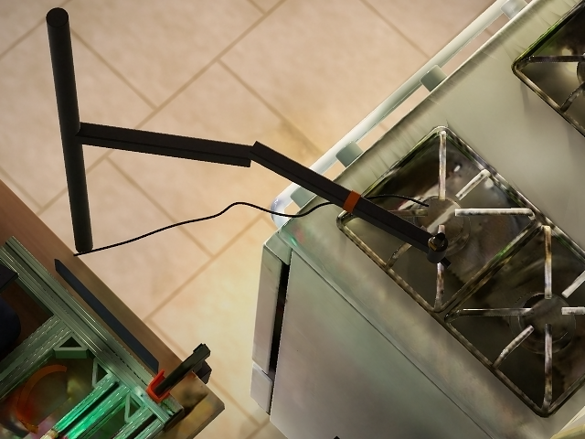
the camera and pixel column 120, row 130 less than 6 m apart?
yes
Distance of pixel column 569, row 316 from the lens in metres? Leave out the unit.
3.1
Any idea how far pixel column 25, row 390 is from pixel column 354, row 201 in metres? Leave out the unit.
0.7
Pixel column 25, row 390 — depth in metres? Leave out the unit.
3.2
